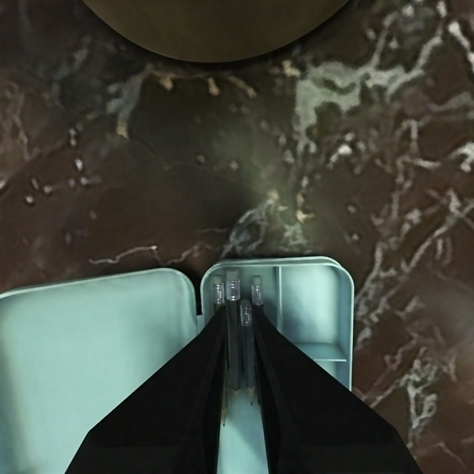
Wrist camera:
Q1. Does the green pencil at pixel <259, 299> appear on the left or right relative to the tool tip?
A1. Right, as far as I can tell.

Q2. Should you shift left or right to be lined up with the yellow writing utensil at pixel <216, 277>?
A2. Left, as far as I can tell.

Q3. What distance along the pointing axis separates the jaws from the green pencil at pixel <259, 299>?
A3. 1.2 centimetres along the approach axis.

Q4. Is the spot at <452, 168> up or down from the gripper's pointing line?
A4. In the end effector's frame, pointing straight at the spot at <452, 168> requires the gripper to move up.

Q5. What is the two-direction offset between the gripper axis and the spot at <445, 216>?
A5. In the gripper frame, pointing the fingers straight at the spot at <445, 216> calls for a shift of 12.6 centimetres to the right and 5.2 centimetres up.

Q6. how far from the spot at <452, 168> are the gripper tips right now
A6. It measures 15.3 centimetres.

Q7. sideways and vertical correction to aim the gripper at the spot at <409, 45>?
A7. 9.6 centimetres to the right and 14.5 centimetres up, then it's aligned.

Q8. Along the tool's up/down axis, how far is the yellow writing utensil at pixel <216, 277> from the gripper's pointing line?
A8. Shift 1.3 centimetres up to line up.

